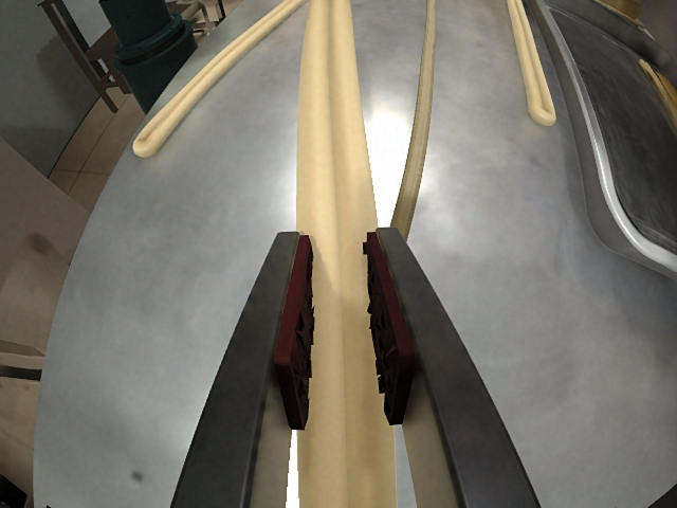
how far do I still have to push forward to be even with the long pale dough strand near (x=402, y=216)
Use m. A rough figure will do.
0.08
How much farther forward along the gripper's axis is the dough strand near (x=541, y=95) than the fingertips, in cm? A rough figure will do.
17
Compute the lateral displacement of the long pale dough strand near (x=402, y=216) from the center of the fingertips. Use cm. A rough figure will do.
3 to the right
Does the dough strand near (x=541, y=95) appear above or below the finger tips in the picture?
above
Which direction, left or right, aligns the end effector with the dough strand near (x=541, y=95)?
right
